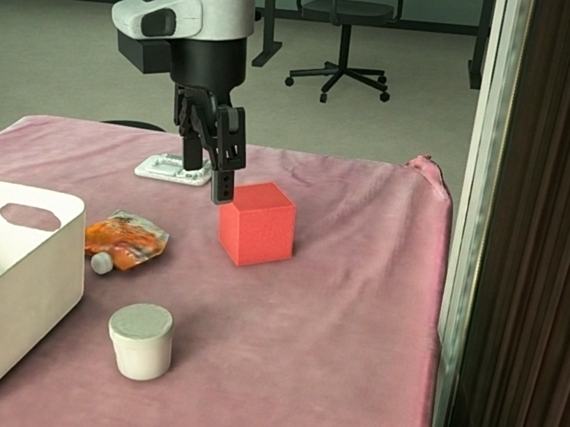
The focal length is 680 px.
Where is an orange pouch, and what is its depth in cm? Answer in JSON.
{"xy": [132, 230], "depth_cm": 78.9}
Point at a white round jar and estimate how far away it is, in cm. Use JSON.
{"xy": [138, 367], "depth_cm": 59.6}
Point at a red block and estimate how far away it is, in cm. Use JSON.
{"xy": [270, 215], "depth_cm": 77.1}
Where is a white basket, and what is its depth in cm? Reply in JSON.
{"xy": [25, 288], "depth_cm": 59.2}
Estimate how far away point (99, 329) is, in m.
0.67
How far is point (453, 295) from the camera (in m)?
0.65
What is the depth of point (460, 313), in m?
0.64
